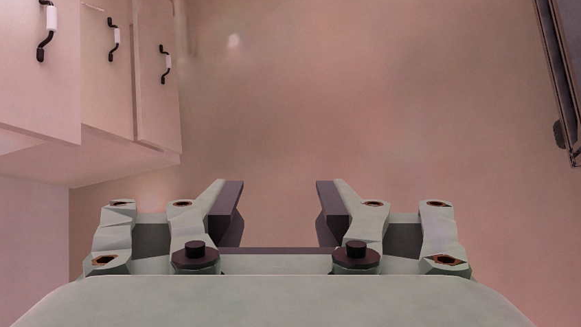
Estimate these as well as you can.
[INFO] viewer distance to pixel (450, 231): 0.12 m
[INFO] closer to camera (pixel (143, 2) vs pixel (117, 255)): Pixel (117, 255)
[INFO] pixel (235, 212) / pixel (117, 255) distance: 0.10 m
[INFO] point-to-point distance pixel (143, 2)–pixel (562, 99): 0.96 m
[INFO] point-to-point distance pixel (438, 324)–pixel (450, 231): 0.06 m
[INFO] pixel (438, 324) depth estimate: 0.06 m
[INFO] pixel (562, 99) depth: 0.69 m
